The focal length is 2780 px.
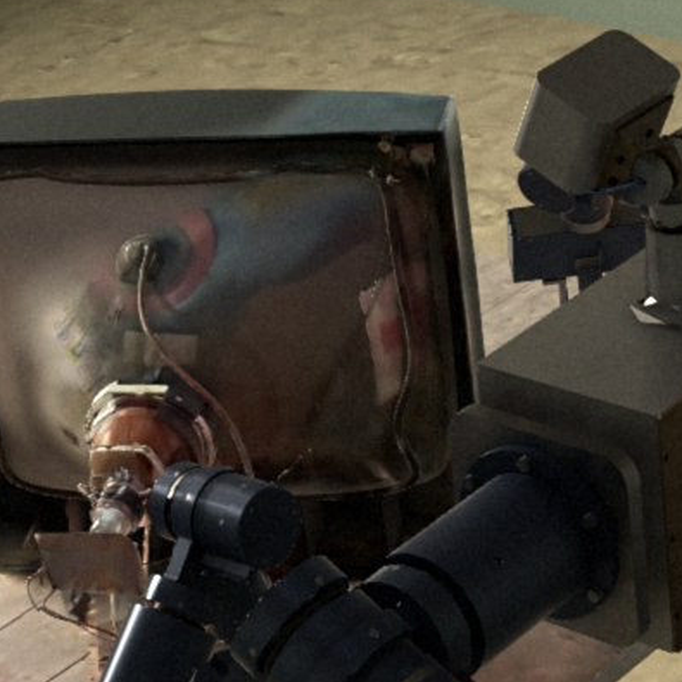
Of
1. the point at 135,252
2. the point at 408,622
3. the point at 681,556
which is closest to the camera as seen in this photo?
the point at 408,622

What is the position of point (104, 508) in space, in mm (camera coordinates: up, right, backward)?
(-142, -200, -2349)

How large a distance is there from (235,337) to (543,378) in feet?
1.604

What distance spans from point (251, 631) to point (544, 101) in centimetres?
45.2

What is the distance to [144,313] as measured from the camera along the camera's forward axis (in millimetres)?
2404

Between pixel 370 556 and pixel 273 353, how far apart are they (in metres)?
0.332

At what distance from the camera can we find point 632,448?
1982mm

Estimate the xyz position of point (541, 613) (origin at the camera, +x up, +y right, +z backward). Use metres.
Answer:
(-0.193, 0.141, -1.960)

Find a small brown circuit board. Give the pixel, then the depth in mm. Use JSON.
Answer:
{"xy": [118, 563], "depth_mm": 2316}

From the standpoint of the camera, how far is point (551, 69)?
203.4 centimetres

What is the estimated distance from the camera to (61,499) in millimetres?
2826

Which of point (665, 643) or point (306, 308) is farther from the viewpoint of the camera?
point (306, 308)

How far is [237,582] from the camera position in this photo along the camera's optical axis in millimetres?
2185

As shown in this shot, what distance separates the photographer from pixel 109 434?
2.413m

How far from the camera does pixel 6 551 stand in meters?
2.795

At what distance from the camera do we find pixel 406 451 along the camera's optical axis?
8.432ft

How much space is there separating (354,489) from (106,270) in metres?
0.332

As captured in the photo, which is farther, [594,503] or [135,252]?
[135,252]
